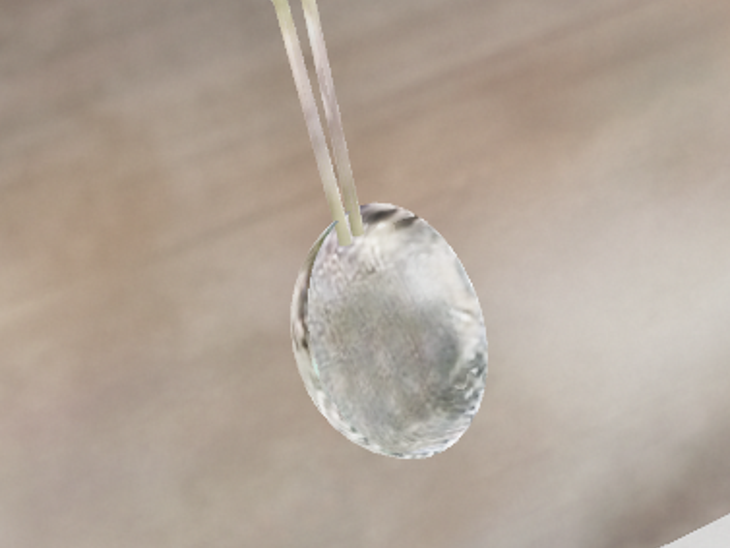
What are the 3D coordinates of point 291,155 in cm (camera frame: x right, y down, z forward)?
(-1.2, -2.0, 48.5)

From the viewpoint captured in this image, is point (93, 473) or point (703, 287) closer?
point (93, 473)

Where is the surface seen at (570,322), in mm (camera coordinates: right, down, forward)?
(36, 9, 520)

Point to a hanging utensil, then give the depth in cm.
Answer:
(394, 397), 43.3 cm

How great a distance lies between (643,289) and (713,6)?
5.2 centimetres

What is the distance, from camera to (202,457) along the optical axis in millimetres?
487

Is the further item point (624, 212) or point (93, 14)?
point (624, 212)

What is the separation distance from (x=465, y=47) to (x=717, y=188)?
6.1cm

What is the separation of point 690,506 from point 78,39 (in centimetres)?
15.3

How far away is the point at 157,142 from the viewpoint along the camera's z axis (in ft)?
1.551

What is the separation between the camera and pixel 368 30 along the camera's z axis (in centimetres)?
48.9

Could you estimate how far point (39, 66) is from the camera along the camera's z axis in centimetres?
46.0

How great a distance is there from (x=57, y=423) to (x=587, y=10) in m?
0.119

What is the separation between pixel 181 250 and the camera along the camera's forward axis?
478 millimetres

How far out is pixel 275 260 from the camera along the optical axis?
488 mm

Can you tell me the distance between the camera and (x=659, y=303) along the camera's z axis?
1.734 feet

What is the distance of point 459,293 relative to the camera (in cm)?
44.5
